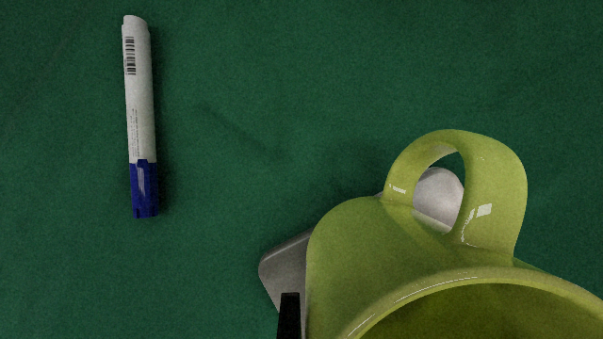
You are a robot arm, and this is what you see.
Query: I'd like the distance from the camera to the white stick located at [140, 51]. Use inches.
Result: 5.6in
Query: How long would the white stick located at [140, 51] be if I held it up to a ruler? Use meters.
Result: 0.091m
